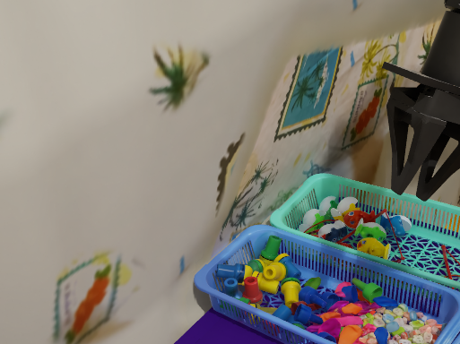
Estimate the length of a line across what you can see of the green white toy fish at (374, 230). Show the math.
Actual size ≈ 3.6 cm
Endpoints: (357, 226), (386, 234)
Size in pixels = √((386 - 357)² + (234 - 226)²) = 30 px
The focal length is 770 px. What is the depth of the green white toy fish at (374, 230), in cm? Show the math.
Distance = focal length · actual size / size in pixels = 770 · 3.6 / 30 = 92.4 cm
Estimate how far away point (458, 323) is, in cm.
76.1
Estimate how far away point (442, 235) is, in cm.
93.6
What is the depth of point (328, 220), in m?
0.969
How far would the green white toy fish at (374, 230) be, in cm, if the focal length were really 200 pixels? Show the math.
Distance = focal length · actual size / size in pixels = 200 · 3.6 / 30 = 24.0 cm
